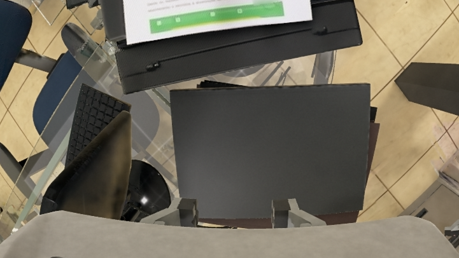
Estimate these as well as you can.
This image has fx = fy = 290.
Q1. Give the two-axis move, ignoring depth, that centers the gripper on the spot at (211, 22). [centimetres] A rough figure will do. Just the number. Positive means right and down.
A1. -3, -13

Q2. How much do the fingers need to go left or right to get in line with the black bound volume located at (303, 134) (centimetres)? A rough figure will do. Just the number. Use signs: + is right.
A2. +9

Q3. Distance the end effector must still advance to draw level with the black bound volume located at (303, 134) (centimetres)? A rough figure will do. Just the number.
A3. 25

